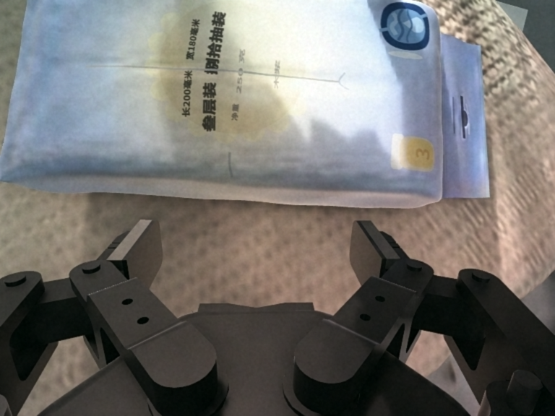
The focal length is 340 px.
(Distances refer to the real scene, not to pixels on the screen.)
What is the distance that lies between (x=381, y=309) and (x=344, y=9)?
0.153 m

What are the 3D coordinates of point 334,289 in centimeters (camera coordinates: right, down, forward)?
(3.6, 5.2, 21.4)

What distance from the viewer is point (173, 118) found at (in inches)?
6.13

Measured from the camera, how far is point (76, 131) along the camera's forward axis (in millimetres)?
153

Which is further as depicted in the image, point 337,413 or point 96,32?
point 96,32

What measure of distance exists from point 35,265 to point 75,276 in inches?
5.39

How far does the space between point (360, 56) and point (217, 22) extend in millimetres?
72

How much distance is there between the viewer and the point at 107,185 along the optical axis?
0.604ft

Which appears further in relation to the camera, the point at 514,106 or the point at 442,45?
the point at 514,106

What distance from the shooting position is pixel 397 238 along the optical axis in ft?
0.724

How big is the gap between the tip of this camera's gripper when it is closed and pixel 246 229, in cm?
6.0

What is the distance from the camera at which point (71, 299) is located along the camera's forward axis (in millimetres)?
97

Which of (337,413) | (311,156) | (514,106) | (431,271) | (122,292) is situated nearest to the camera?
(337,413)

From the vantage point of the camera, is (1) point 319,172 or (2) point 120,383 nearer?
(2) point 120,383

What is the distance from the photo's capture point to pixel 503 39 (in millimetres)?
243

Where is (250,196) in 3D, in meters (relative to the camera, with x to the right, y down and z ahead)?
(-0.015, -0.006, 0.189)

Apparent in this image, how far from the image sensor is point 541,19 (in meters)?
1.118

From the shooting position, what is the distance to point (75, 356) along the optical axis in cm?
19.8

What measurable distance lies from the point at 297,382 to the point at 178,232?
165mm

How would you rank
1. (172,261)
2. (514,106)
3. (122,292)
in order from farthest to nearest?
(514,106) → (172,261) → (122,292)

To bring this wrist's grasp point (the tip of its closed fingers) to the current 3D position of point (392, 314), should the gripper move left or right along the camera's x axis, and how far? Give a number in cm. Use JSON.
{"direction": "right", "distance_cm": 3.6}

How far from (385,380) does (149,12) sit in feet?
0.592

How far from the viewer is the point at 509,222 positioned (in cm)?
22.6

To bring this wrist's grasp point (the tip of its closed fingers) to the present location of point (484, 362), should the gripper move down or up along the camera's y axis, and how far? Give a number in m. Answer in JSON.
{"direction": "down", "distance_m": 0.028}

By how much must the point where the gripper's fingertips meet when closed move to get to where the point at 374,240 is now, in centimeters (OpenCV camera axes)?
(4.6, 0.0, -2.9)

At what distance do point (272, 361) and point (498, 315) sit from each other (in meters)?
0.060

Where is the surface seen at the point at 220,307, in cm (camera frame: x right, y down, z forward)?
(-1.5, 2.7, 9.0)
